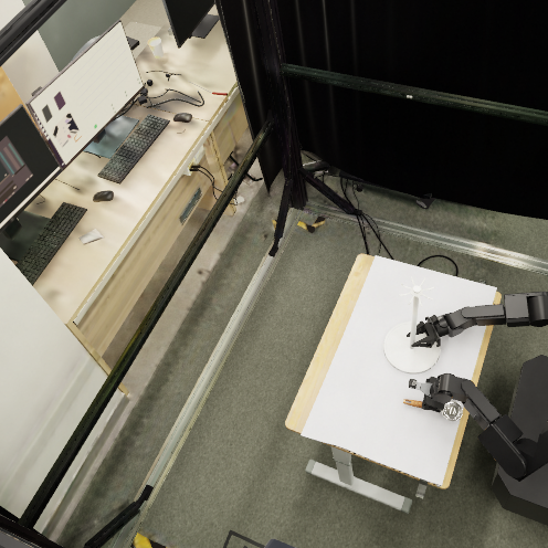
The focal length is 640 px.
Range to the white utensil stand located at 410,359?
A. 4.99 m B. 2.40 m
B
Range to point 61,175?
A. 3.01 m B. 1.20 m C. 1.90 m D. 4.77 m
A
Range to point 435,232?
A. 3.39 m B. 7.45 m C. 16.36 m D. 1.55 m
A
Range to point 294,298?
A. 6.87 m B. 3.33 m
B
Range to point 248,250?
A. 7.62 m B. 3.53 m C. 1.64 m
B
